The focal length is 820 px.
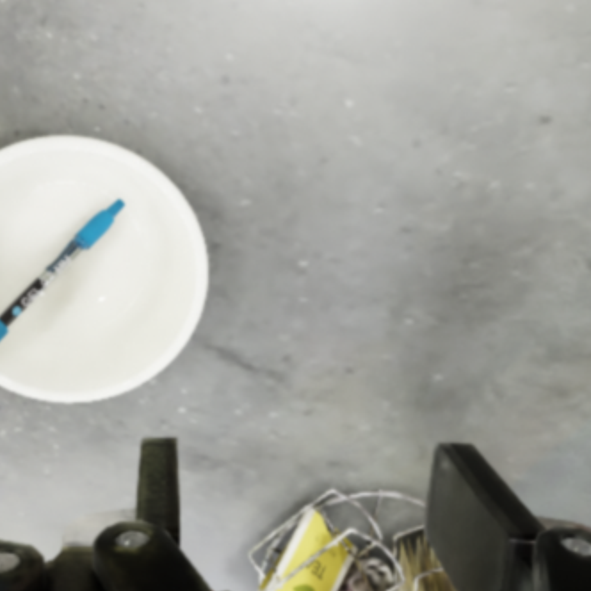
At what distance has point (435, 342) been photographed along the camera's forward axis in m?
0.503

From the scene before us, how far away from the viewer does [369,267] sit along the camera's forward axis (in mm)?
475

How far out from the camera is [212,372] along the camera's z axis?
477mm

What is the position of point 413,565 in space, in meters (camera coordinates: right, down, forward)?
(0.074, 0.173, 0.526)

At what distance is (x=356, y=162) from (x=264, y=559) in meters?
0.263

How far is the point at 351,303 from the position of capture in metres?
0.481

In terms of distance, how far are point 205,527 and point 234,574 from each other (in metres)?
0.045

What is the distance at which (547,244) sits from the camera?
1.626ft

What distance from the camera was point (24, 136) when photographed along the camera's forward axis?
40.4 cm

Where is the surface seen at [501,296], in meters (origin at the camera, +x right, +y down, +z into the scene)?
(0.116, 0.003, 0.501)

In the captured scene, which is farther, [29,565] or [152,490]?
[152,490]

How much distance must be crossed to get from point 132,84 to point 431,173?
16.6cm

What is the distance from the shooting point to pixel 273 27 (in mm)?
415

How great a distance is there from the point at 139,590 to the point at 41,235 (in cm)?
34.0

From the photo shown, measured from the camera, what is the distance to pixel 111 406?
0.470 meters
